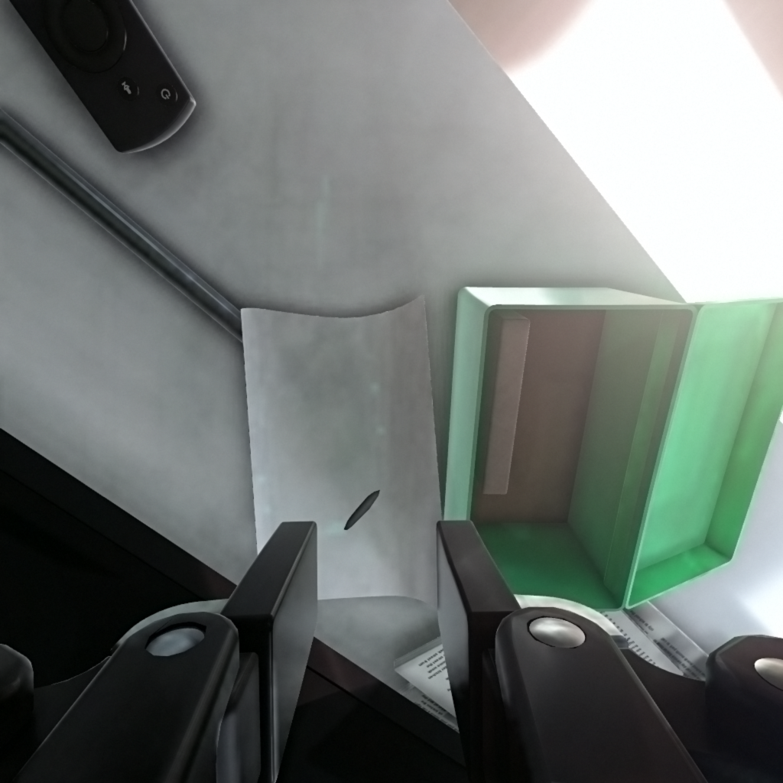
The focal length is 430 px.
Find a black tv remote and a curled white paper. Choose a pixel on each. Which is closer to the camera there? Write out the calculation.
Black tv remote: pixel (141, 90), depth ~ 16.7 cm
Curled white paper: pixel (347, 385), depth ~ 21.5 cm
Comparison: 16.7 < 21.5
Answer: black tv remote
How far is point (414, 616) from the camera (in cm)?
28.3
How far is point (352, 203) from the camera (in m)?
0.198
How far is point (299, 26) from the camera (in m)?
0.175
